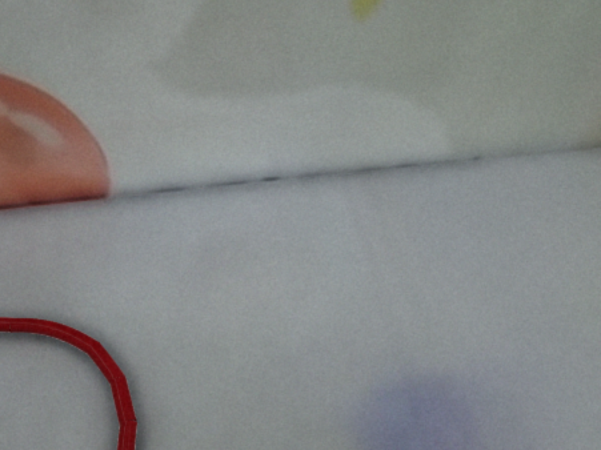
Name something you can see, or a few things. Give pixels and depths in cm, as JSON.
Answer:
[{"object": "stethoscope hose", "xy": [28, 324], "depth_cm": 25.7}]

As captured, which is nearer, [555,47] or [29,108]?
[29,108]

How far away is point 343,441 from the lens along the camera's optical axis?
24.7 cm

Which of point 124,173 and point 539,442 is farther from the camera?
point 124,173

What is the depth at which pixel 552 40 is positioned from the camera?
309 millimetres

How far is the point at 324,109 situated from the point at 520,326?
194 millimetres

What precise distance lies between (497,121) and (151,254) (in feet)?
0.93

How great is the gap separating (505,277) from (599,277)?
7.3 cm

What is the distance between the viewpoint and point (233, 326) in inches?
10.99

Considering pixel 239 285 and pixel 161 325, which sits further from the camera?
pixel 239 285

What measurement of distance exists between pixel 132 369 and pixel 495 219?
27.8 centimetres

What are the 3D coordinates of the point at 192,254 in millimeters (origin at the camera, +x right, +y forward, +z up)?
(-72, 306, -20)

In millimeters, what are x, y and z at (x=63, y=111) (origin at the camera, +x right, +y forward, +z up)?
(-137, 264, 66)

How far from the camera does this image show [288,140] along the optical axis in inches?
12.76

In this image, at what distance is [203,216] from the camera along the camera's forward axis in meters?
0.33

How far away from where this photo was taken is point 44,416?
24.0 cm

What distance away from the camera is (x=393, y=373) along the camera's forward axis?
0.893 ft

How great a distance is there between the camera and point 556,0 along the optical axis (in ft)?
0.93
